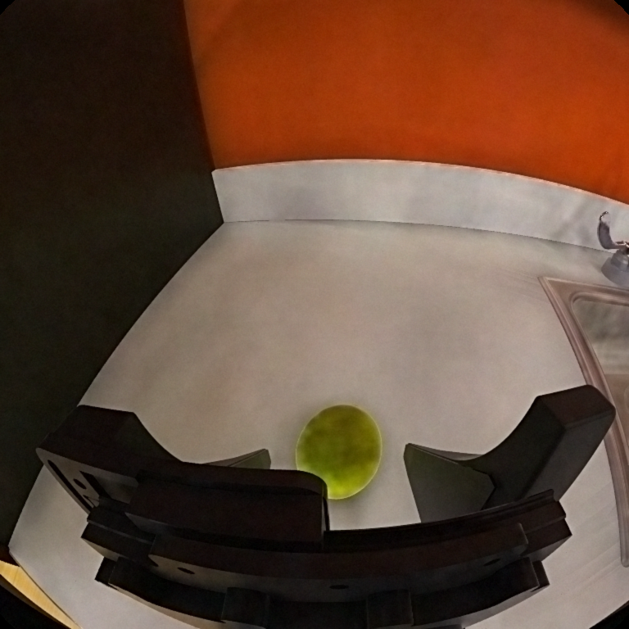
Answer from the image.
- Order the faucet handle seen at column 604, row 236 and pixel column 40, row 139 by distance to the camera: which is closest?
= pixel column 40, row 139
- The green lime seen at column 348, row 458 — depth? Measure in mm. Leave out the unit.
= 151
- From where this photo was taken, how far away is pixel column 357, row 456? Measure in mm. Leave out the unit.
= 153
